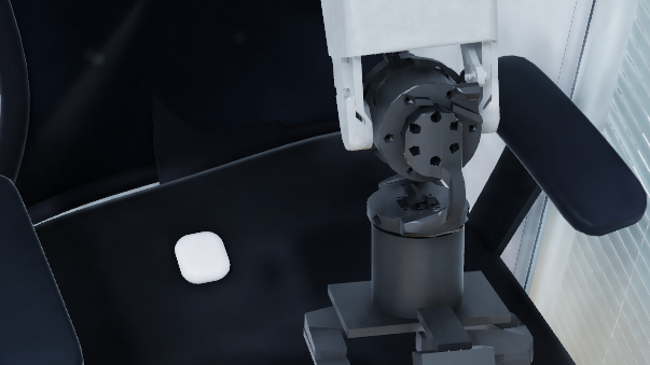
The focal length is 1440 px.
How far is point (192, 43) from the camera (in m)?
1.570
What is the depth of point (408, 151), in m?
0.831
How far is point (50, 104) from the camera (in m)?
1.473
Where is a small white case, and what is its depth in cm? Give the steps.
Pixel: (197, 257)
Edge pixels: (178, 264), (225, 250)
Apparent span = √((225 − 178)² + (264 − 250)²) = 49 px
Actual span ≈ 5.1 cm
Distance from the camera = focal length × actual span ÷ apparent span = 1440 × 5.1 ÷ 49 = 149.9 cm
